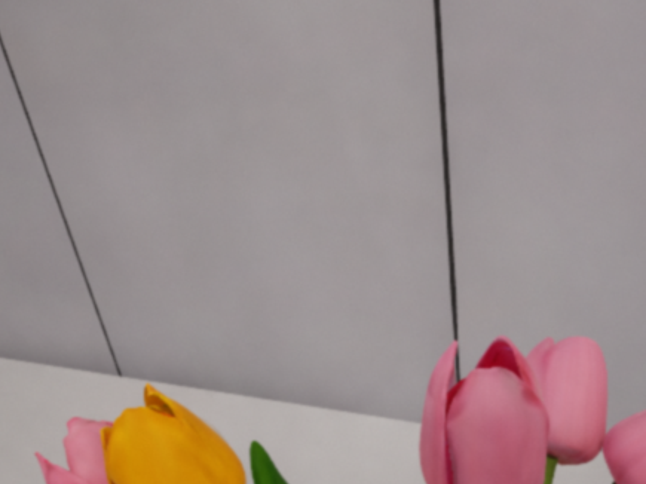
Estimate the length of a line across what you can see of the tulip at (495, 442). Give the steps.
Real size ≈ 3.2 cm
Endpoints: (420, 435), (546, 447)
Size in the image = √((546 - 420)² + (447 - 435)²) = 127 px
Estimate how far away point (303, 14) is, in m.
0.47
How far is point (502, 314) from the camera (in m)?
0.53
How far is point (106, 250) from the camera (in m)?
0.65
